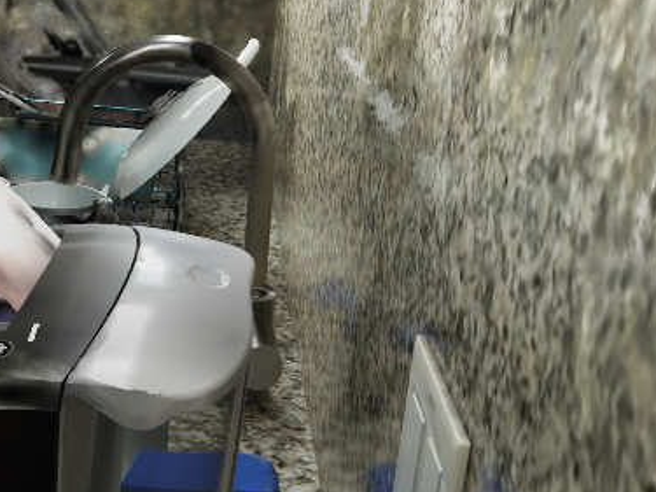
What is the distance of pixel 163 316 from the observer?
0.439m

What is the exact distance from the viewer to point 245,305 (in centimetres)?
46.6

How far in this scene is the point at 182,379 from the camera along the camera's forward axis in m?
0.406

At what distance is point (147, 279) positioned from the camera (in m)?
0.467

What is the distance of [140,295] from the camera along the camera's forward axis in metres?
0.451

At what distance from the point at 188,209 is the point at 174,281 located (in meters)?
1.194

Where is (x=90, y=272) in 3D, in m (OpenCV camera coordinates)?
(-0.107, 0.012, 0.468)

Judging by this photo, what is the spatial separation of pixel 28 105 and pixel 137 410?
4.270 ft

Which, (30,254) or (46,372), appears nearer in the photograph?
(46,372)

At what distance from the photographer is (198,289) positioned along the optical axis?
468 millimetres

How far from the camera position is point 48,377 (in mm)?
395

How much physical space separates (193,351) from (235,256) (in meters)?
0.114

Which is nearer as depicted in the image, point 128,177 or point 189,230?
point 128,177

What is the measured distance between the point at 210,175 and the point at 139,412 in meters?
1.484

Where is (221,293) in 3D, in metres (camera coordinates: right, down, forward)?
(-0.048, 0.021, 0.470)

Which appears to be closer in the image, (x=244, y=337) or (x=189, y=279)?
(x=244, y=337)

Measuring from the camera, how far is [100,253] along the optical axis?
493 mm
